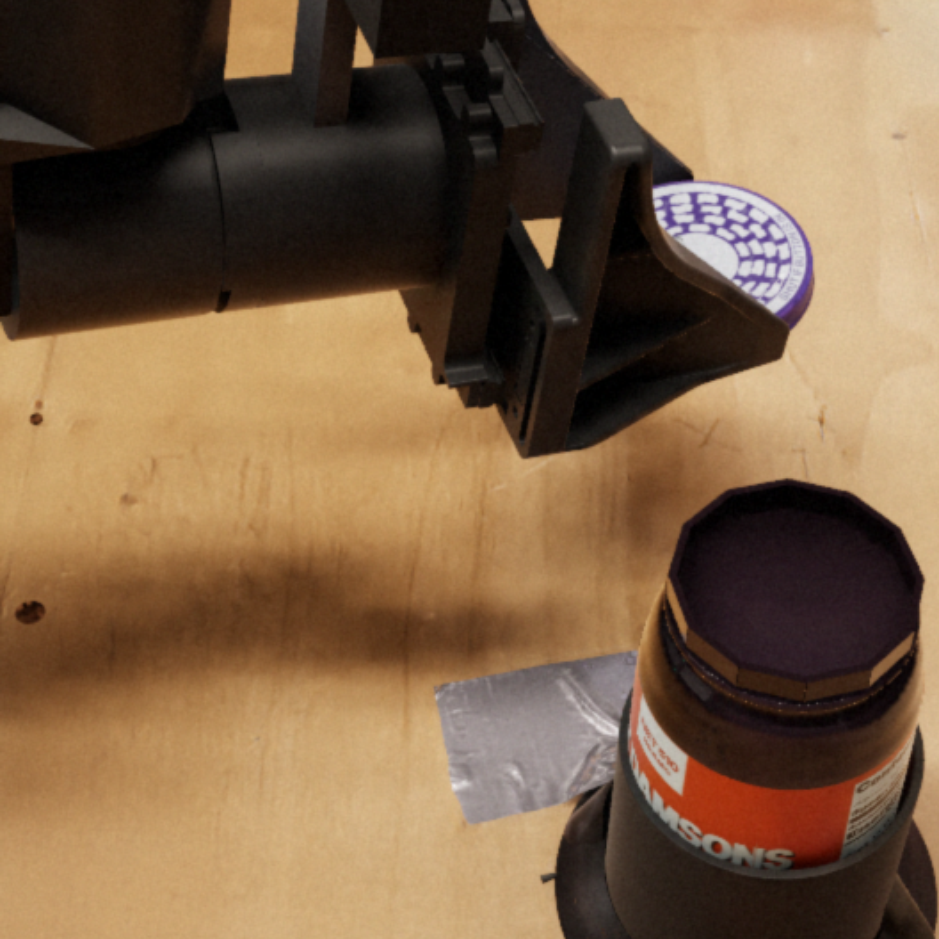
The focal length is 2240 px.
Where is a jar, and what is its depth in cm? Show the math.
Pixel: (746, 689)
Opposite edges: (738, 864), (821, 485)
Span in the image = √((821 - 738)² + (864 - 485)²) = 388 px
Physical span ≈ 9.4 cm
Depth = focal length · physical span / span in the image = 2240 · 9.4 / 388 = 54.3 cm
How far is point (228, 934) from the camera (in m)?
0.597
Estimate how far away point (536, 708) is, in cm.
65.6
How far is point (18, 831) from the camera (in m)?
0.615
